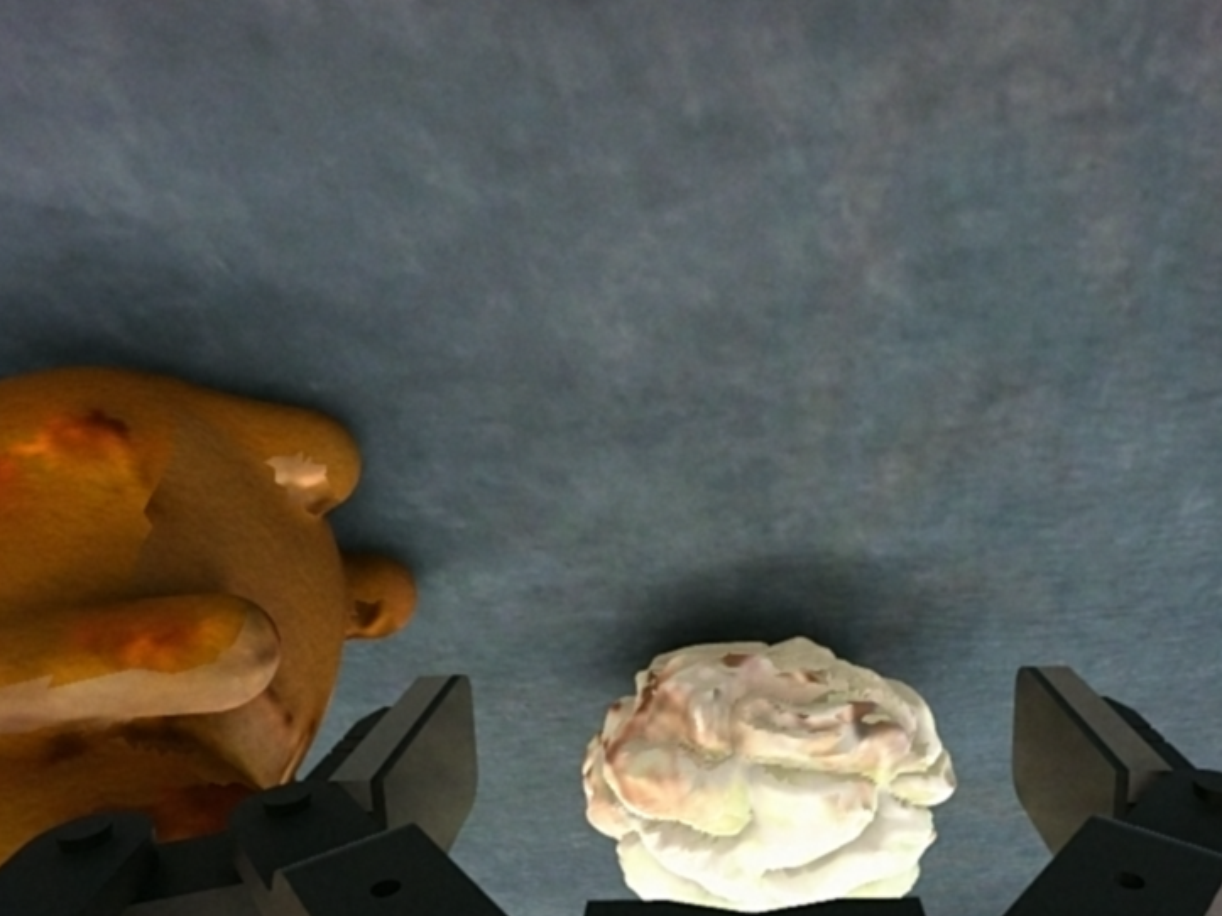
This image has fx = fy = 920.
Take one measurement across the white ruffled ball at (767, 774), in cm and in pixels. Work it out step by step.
Physical size ≈ 12.1 cm
Opposite edges: (584, 788), (949, 761)
Size in the image = √((949 - 584)² + (788 - 761)²) = 366 px
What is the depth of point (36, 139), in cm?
19.7
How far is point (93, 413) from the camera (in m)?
0.211
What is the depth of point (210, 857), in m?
0.100
